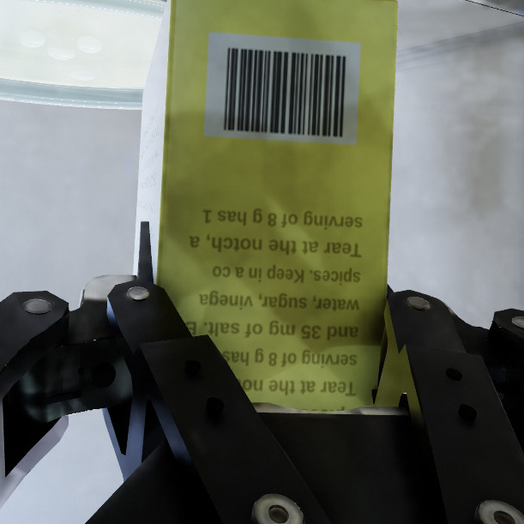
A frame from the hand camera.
The gripper-frame move from the fingertips to the glass turntable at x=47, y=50 is 7.2 cm left, 3.4 cm up and 17.2 cm forward.
